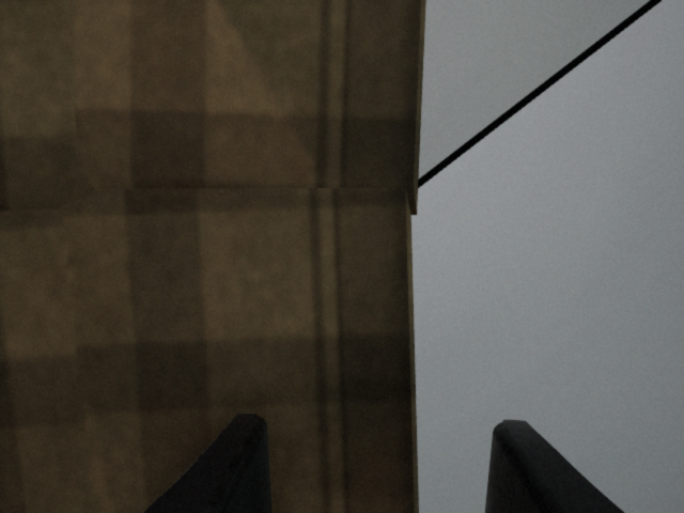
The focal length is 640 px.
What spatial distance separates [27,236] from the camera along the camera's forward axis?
0.405 feet

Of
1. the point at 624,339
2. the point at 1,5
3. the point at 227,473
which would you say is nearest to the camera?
the point at 227,473

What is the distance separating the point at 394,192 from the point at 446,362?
0.359 metres

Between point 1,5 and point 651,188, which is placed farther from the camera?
point 651,188

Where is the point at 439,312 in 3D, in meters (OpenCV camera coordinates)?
(0.072, 0.041, 0.470)

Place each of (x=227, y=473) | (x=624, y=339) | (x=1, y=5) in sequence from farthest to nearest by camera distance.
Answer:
(x=624, y=339) > (x=1, y=5) > (x=227, y=473)

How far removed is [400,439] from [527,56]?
1.350 feet

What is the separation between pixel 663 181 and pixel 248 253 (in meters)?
0.417

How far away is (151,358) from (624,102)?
0.438 meters

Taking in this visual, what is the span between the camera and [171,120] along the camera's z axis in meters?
0.122

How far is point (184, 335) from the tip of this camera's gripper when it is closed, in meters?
0.045

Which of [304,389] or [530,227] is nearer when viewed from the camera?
[304,389]

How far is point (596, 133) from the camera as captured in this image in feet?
1.530

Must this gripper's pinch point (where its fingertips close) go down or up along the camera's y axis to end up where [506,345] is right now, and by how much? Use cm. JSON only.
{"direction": "down", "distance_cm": 2.6}

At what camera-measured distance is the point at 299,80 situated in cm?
12.1

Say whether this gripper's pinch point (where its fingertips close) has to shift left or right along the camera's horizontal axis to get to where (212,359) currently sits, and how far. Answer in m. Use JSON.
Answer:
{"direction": "left", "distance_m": 0.032}

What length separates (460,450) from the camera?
458 mm

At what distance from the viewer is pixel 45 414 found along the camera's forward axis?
12.7 centimetres

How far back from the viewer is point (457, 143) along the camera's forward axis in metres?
0.480

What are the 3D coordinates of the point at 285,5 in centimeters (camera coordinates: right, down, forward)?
(-1.1, -4.7, 12.0)

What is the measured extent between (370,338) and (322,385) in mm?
13

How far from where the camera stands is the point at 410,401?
12.8 centimetres

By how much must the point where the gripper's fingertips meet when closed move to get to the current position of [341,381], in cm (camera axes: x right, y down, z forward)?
(-0.7, -1.3, 0.9)

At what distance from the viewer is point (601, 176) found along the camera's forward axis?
0.463m

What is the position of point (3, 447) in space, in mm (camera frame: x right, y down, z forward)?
(-67, 38, 127)

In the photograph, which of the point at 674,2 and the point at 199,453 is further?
the point at 674,2
